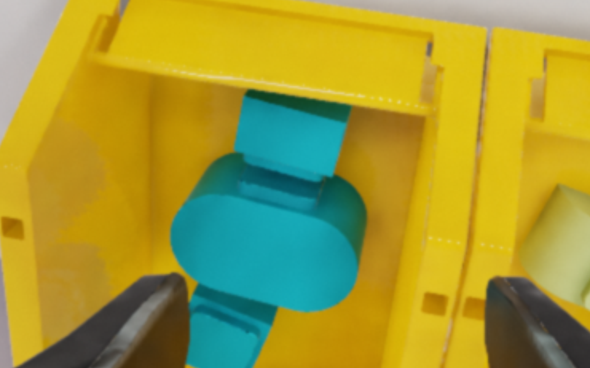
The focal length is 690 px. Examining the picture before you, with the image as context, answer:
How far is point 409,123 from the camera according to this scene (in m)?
0.234

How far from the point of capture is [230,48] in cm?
19.4

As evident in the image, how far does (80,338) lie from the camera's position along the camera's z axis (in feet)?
0.295

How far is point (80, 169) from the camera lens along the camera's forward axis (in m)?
0.207

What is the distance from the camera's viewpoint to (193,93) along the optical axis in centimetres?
24.5

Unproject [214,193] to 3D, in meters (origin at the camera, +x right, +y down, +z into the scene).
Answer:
(-0.026, 0.003, 0.226)

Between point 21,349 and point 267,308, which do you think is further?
point 267,308

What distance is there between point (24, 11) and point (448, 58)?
0.497 feet

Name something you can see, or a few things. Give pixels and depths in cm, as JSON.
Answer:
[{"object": "blue oval toy brick", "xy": [276, 219], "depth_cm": 22.5}]

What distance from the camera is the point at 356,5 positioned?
22.1cm

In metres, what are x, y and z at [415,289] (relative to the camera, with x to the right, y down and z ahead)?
(0.030, 0.026, 0.174)

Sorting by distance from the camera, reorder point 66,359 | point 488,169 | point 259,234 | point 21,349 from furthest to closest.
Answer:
point 259,234
point 21,349
point 488,169
point 66,359

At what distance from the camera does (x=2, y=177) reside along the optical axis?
0.181 metres

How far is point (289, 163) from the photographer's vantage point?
21.4 cm

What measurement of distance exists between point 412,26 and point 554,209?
0.087 meters

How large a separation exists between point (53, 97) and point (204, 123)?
71 millimetres

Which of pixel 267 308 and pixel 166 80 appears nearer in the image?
pixel 166 80

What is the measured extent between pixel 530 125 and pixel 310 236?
0.080 m
